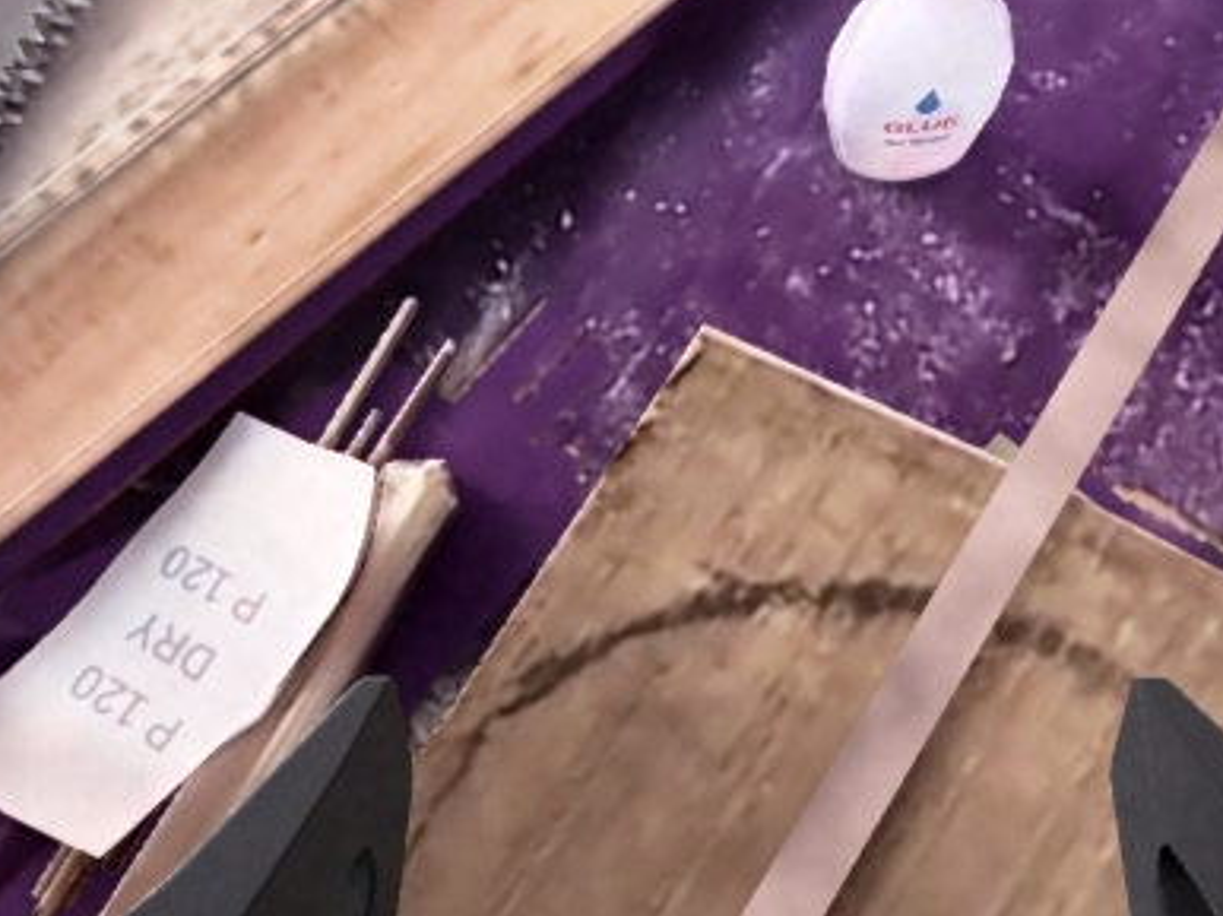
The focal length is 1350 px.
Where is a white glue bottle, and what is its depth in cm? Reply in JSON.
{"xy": [917, 93], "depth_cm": 32.6}
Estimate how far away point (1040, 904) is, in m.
0.254
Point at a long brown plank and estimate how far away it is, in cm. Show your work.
Pixel: (172, 315)
Edges: (203, 96), (341, 269)
Size in the image = √((341 - 203)² + (269 - 96)²) = 221 px
True size ≈ 6.1 cm
Distance from the camera = focal length × true size / size in the image = 1350 × 6.1 / 221 = 37.3 cm
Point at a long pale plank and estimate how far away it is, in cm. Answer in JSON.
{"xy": [175, 17], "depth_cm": 35.8}
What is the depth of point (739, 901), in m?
0.258
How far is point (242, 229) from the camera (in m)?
0.349
